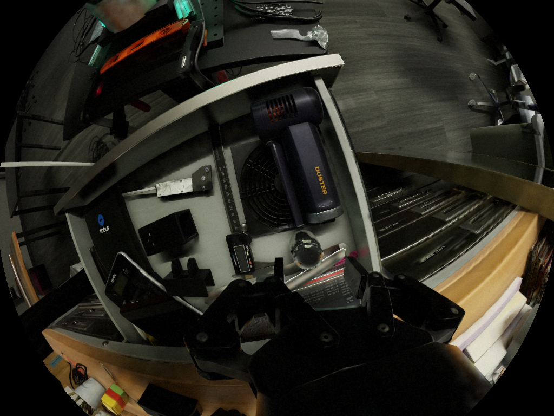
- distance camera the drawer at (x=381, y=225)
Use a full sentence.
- From the viewpoint of this photo, the drawer at (x=381, y=225) is 42.7 centimeters away.
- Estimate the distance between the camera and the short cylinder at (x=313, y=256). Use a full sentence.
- The camera is separated from the short cylinder at (x=313, y=256) by 21.2 centimeters.
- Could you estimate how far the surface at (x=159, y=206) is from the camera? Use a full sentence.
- Looking through the camera, the surface at (x=159, y=206) is about 27.3 centimeters away.
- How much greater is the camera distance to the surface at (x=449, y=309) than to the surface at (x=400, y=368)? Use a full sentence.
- The surface at (x=449, y=309) sits deeper in the scene than the surface at (x=400, y=368), by 3.7 centimeters.
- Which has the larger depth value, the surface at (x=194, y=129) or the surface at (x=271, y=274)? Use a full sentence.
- Between the surface at (x=194, y=129) and the surface at (x=271, y=274), the greater distance from the camera belongs to the surface at (x=194, y=129).
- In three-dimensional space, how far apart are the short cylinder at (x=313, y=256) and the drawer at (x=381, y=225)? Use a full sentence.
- The vector from the short cylinder at (x=313, y=256) to the drawer at (x=381, y=225) has a length of 30.4 centimeters.
